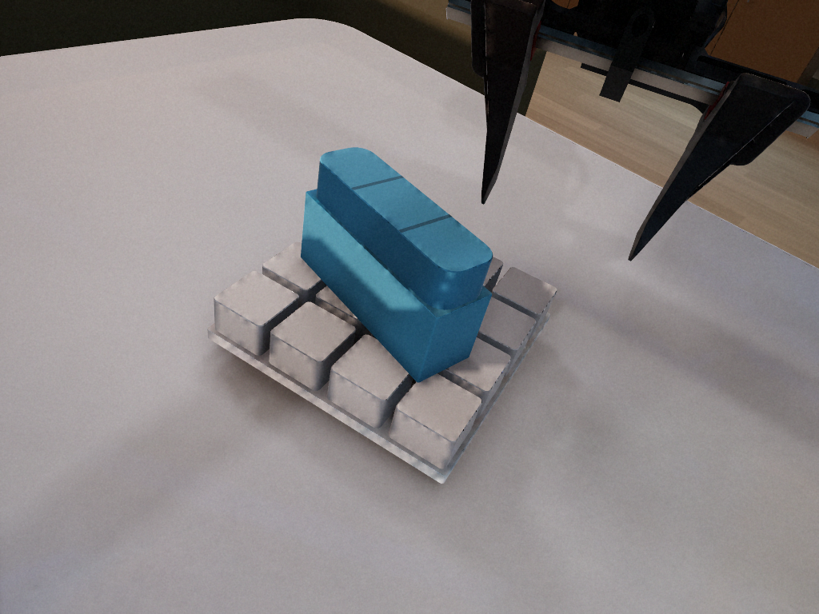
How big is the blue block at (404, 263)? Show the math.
True span ≈ 9.9 cm
Edges: (319, 171), (475, 339)
Apparent span = √((475 - 319)² + (339 - 171)²) = 229 px
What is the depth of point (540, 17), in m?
0.261
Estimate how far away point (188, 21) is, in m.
1.395
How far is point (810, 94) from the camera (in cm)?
25.4
